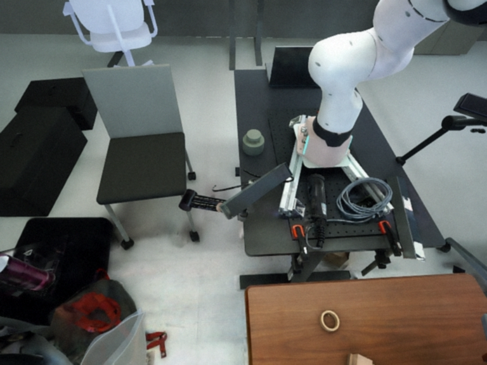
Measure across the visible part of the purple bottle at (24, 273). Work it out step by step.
Real span ≈ 7.7 cm
Edge pixels: (20, 286), (28, 264)
Span in the image = √((28 - 20)² + (286 - 264)²) = 23 px
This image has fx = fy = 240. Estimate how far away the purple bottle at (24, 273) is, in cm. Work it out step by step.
Distance = focal length × real span / span in the image = 240 × 7.7 / 23 = 80.3 cm
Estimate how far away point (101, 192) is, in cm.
112.2
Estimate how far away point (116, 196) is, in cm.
111.3
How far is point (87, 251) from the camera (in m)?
1.28
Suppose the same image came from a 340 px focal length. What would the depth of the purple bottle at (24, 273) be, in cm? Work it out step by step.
Distance = focal length × real span / span in the image = 340 × 7.7 / 23 = 113.8 cm
